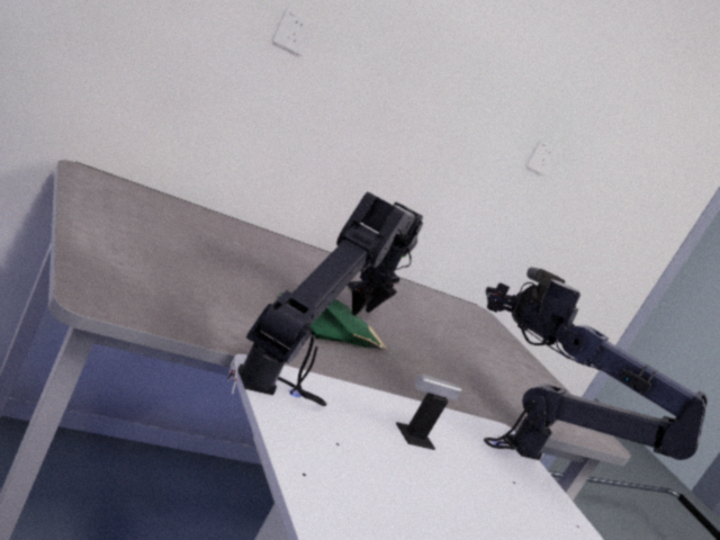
point (362, 55) depth value	1.95m
distance camera to point (460, 44)	2.03m
additional distance point (659, 253) beyond point (246, 296)	1.05m
point (674, 262) z distance from camera	2.65m
